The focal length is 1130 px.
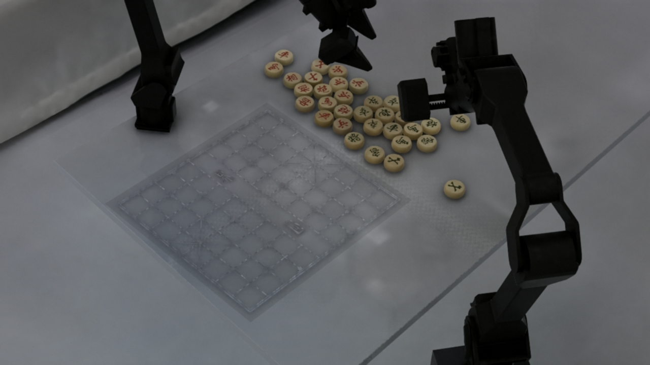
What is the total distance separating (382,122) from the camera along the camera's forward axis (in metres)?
2.110

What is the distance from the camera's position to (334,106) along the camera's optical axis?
6.980 ft

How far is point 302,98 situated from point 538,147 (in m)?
0.784

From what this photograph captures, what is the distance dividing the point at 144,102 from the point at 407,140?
47.7cm

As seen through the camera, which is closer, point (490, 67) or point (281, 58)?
point (490, 67)

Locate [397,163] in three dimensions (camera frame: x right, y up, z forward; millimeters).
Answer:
(129, 34, 2020)

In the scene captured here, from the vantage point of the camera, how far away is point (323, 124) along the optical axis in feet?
6.881

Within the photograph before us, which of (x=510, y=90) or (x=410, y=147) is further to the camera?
(x=410, y=147)

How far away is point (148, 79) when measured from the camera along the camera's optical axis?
6.512ft

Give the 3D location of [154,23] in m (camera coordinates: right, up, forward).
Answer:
(-0.291, 0.271, 1.932)

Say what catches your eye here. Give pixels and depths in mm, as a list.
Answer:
- translucent chess mat (241, 240): 1891 mm

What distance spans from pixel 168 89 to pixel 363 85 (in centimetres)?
39.1

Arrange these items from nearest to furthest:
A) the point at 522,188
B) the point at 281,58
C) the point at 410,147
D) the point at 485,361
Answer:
the point at 522,188 → the point at 485,361 → the point at 410,147 → the point at 281,58

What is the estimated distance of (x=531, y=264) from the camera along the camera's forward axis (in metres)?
1.377

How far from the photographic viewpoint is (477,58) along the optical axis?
5.098 feet

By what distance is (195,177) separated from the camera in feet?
6.542

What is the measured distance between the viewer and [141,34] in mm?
1937

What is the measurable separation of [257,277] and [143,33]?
0.466 m
